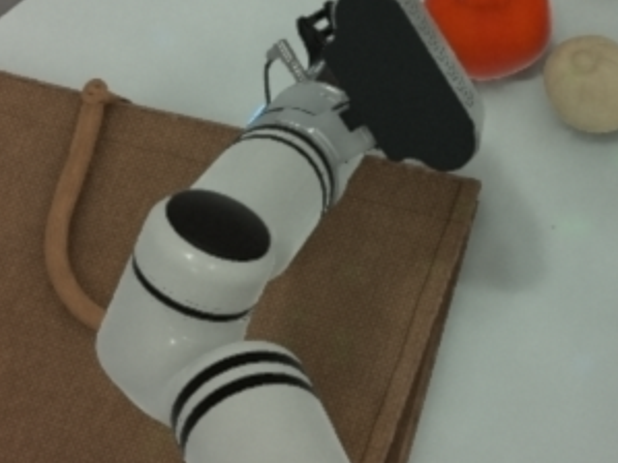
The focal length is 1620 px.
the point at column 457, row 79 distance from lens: 77.3 cm
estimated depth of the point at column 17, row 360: 98.4 cm
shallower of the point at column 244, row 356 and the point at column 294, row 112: The point at column 244, row 356
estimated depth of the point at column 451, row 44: 101.6 cm
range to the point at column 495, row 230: 101.7 cm
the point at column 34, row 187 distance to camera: 102.6 cm
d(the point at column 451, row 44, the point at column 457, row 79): 24.8 cm
